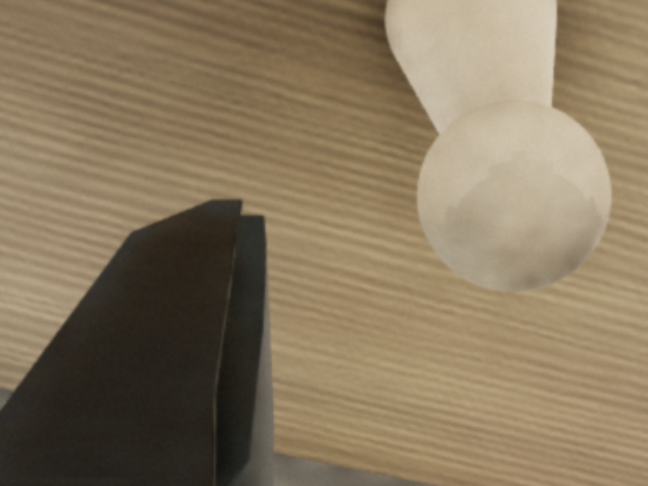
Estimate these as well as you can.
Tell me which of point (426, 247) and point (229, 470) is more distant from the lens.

point (426, 247)

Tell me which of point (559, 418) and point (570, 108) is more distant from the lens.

point (559, 418)

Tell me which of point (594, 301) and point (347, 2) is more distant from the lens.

point (594, 301)

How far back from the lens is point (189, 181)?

approx. 178 mm

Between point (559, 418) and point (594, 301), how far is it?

approx. 25 mm

